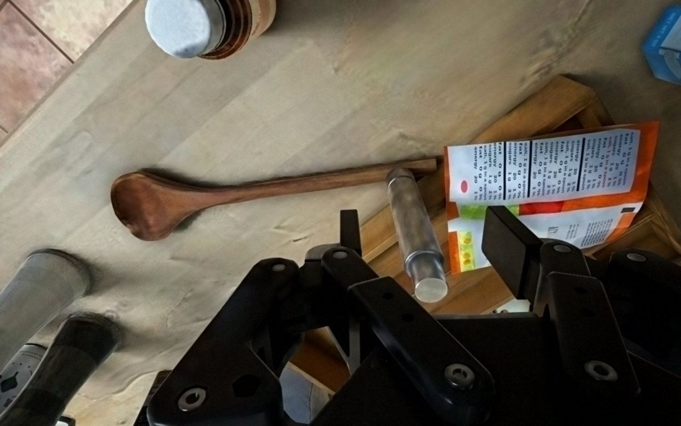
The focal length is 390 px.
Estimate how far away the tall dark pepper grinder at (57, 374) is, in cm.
39.0
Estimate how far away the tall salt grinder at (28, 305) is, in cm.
34.9
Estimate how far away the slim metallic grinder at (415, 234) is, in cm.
25.3
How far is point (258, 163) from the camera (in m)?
0.352
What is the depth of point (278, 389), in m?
0.075
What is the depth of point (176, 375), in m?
0.078
